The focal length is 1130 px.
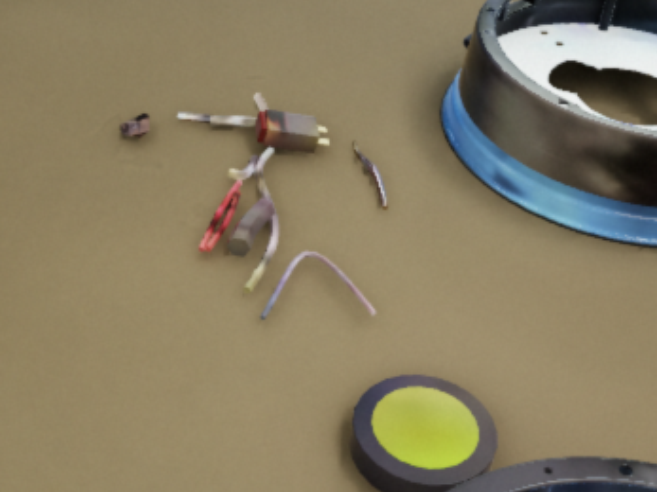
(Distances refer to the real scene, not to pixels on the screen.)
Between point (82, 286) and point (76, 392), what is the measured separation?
0.077 m

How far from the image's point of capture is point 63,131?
0.714 metres

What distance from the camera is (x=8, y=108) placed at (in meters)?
0.728

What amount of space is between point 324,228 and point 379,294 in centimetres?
6.3

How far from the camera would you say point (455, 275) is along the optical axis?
64.2 cm

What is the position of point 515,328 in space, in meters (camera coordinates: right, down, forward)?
(0.100, 0.044, 0.612)

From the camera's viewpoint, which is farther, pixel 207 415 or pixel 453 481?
pixel 207 415

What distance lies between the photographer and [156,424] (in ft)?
1.751

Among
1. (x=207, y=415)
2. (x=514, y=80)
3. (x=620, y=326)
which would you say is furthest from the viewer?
(x=514, y=80)

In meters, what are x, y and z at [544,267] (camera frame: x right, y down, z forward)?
(0.124, 0.012, 0.655)

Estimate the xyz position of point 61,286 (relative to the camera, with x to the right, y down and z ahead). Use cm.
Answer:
(-14.3, 2.2, 60.1)

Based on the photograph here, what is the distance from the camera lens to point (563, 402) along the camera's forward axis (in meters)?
0.573

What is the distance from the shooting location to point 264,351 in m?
0.579

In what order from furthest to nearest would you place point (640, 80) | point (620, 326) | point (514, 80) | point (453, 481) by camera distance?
point (640, 80) → point (514, 80) → point (620, 326) → point (453, 481)

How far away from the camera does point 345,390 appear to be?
0.564 metres

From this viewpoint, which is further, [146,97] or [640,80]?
[640,80]

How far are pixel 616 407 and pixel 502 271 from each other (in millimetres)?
109

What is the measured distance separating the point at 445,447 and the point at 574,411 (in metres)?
0.085

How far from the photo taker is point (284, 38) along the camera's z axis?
83.5cm

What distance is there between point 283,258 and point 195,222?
58 mm

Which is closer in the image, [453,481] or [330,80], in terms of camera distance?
[453,481]

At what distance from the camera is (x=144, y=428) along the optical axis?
53.1 centimetres

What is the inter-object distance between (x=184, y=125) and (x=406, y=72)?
0.577 ft
